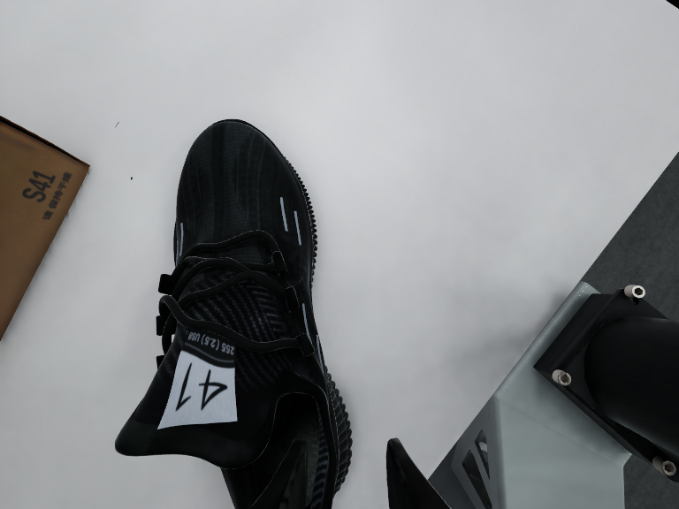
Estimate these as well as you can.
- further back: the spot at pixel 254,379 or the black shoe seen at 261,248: The black shoe seen at 261,248
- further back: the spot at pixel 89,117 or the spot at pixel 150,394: The spot at pixel 89,117
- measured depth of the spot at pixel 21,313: 205 mm
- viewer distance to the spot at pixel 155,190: 216 mm
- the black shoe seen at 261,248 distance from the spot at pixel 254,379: 66 mm
